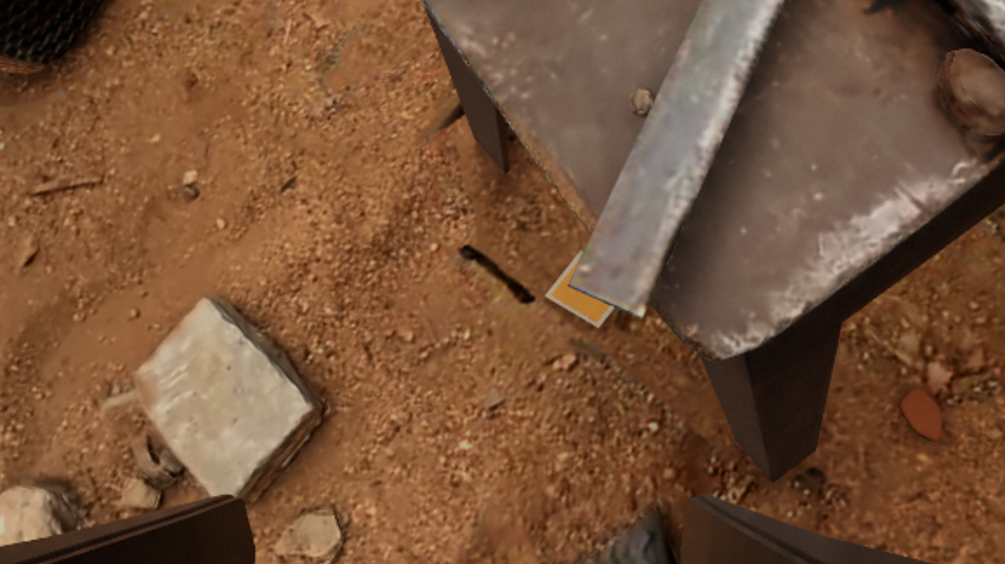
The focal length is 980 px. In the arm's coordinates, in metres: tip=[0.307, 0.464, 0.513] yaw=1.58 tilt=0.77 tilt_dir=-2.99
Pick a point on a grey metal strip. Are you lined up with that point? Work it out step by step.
Grey metal strip: at (691, 89)
Where the gripper would land, going straight down: (634, 433)
Offset right in the picture ≈ 0.034 m
Offset up in the picture ≈ 0.092 m
Picture right, in the arm's axes = (cos(yaw), sin(yaw)) = (cos(1.58), sin(1.58)) = (-0.009, 1.000)
Picture up, in the arm's axes = (-sin(yaw), cos(yaw)) = (-1.000, -0.009)
Move = offset right × picture right + offset up × picture up = 0.034 × (-0.009, 1.000) + 0.092 × (-1.000, -0.009) = (-0.092, 0.033) m
Goal = tip + move = (0.307, 0.464) + (-0.092, 0.033) = (0.215, 0.497) m
Distance to move = √((-0.092)² + 0.033²) = 0.098 m
Lined up (within 0.02 m)? 0.098 ≥ 0.02, so no
